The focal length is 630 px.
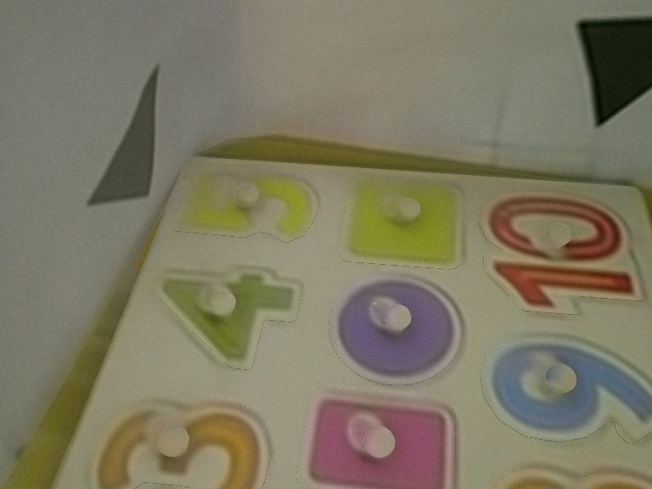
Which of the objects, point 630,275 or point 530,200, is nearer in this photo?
point 630,275

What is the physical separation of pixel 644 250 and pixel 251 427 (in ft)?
0.589

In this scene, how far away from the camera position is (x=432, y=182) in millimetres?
300

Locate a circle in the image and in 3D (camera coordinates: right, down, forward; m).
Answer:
(422, 331), at (0.038, 0.034, 0.248)

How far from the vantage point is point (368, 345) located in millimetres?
246

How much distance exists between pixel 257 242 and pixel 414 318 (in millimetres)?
79

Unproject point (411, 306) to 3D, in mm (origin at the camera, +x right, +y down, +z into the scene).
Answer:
(35, 25, 256)

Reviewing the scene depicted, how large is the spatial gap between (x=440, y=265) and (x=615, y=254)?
0.245ft

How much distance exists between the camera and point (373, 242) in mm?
279

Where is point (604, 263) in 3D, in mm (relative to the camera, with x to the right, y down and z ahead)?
(117, 8, 265)

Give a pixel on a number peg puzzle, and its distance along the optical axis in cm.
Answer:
[199, 374], 24.1 cm

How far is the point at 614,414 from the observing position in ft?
0.732

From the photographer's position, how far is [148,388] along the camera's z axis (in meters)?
0.238

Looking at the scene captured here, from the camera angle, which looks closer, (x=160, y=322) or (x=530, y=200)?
(x=160, y=322)

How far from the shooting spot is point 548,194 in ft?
0.958

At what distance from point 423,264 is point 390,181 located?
0.170ft

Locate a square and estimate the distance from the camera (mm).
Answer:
[383, 210], 290 mm

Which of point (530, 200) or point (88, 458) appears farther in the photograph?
point (530, 200)

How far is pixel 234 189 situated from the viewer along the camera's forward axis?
0.996ft

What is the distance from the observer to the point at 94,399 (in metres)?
0.236

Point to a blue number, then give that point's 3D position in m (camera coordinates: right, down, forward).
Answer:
(559, 380), at (0.082, 0.048, 0.220)
